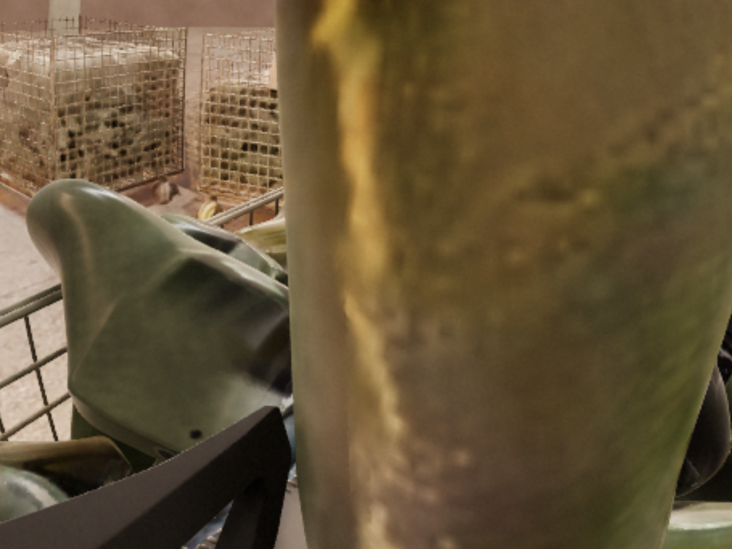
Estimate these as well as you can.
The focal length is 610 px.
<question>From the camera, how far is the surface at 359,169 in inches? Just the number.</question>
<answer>2.8</answer>
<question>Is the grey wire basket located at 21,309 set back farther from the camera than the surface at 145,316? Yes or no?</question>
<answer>yes</answer>
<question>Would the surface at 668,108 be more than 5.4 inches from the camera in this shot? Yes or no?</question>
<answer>no</answer>
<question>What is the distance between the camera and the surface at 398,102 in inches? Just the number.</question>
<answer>2.7</answer>
